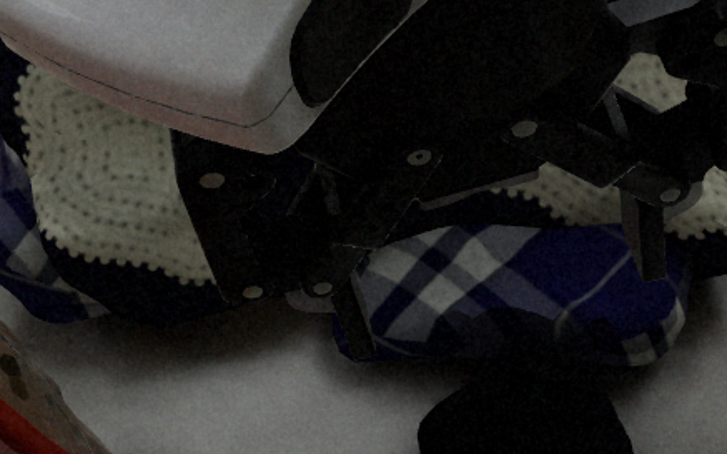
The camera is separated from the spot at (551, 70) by 12.1 in.
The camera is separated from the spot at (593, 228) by 19.3 in.
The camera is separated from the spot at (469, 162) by 14.1 in.
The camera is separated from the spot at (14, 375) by 13.0 in.
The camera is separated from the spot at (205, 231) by 14.1 in.
